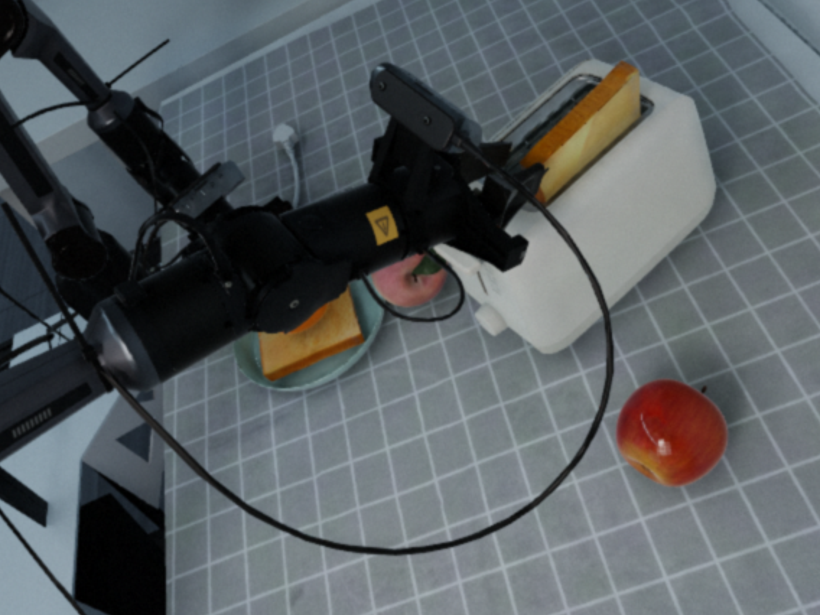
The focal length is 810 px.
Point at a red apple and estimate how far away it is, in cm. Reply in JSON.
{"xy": [685, 432], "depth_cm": 58.8}
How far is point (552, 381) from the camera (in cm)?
73.8
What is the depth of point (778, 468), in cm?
61.8
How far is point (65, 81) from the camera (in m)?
0.842
